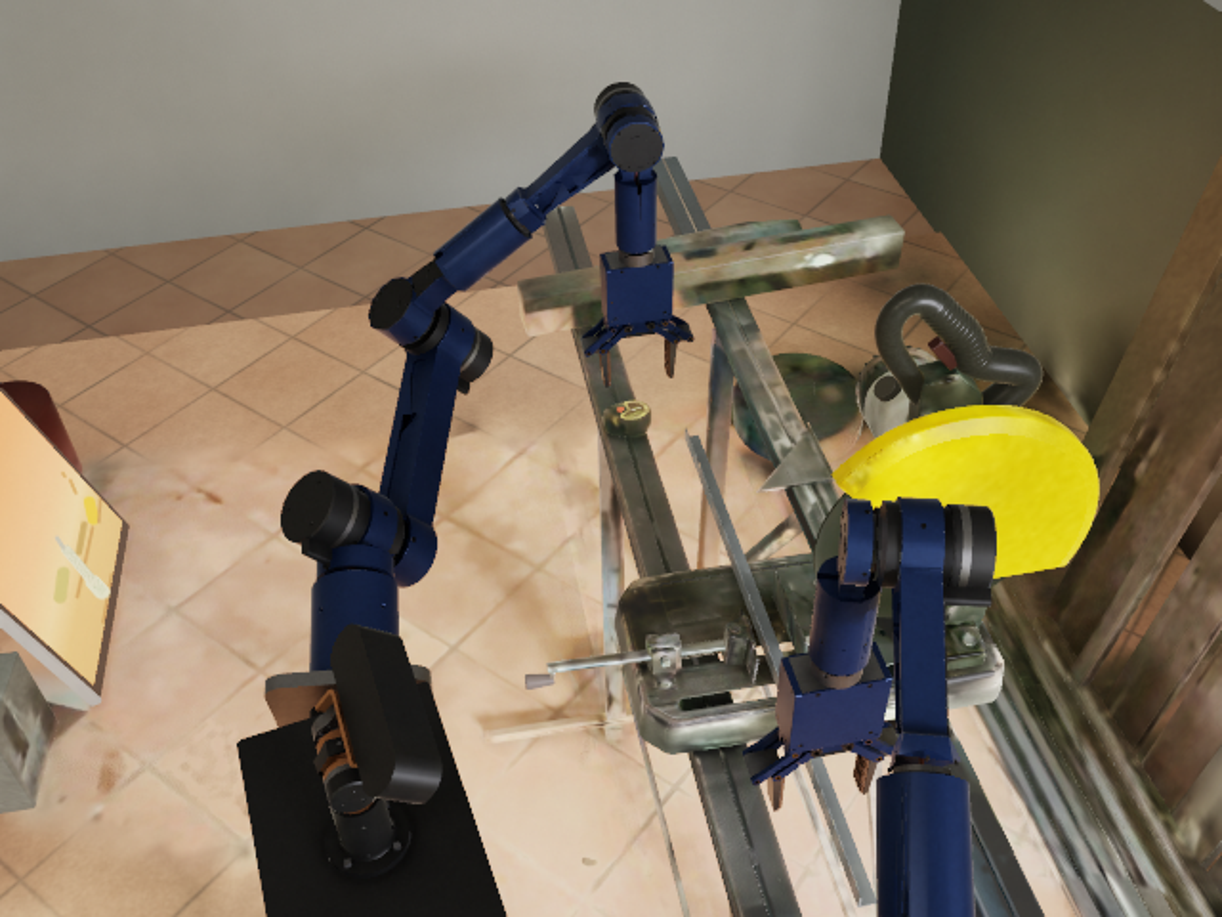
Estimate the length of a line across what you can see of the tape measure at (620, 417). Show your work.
Real size ≈ 7.4 cm
Opposite edges: (603, 417), (651, 417)
Apparent size = 651 - 603 = 48 px
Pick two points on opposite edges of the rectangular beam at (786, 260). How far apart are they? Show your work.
Real size ≈ 9.9 cm
Opposite edges: (781, 233), (791, 288)
Apparent size = √((791 - 781)² + (288 - 233)²) = 56 px
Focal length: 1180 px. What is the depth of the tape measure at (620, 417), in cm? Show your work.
Depth = focal length · real size / apparent size = 1180 · 7.4 / 48 = 181.9 cm
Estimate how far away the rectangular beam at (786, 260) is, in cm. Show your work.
Depth = focal length · real size / apparent size = 1180 · 9.9 / 56 = 208.6 cm
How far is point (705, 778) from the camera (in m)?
1.39
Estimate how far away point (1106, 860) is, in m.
2.30
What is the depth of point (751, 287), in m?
2.11
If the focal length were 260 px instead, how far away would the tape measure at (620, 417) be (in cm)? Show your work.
Depth = focal length · real size / apparent size = 260 · 7.4 / 48 = 40.1 cm
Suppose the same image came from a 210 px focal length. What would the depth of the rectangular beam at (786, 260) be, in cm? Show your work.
Depth = focal length · real size / apparent size = 210 · 9.9 / 56 = 37.1 cm
